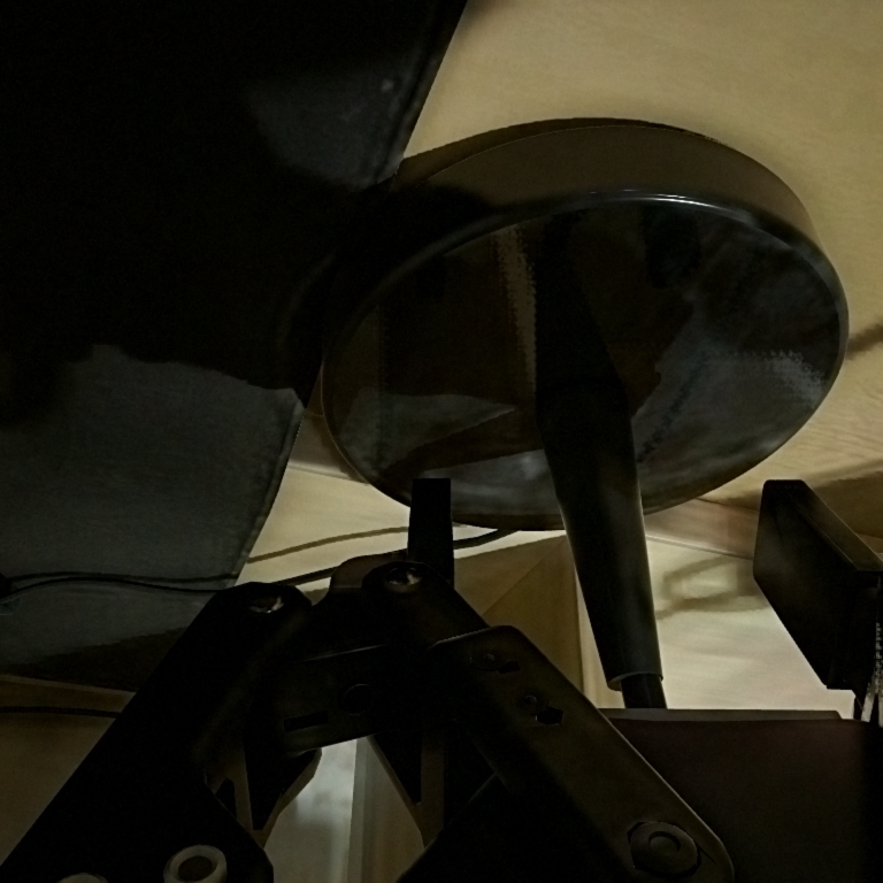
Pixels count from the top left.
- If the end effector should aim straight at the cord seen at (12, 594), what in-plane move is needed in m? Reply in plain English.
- Go 0.176 m to the left and 0.075 m down.
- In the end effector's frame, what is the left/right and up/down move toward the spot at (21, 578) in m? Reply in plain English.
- Translate 0.175 m to the left and 0.073 m down.
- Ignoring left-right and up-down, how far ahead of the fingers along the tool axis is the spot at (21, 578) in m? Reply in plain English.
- Roughly 0.101 m ahead of the tips.
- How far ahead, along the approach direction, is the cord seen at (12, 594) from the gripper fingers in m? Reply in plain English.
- I'd say 0.094 m.
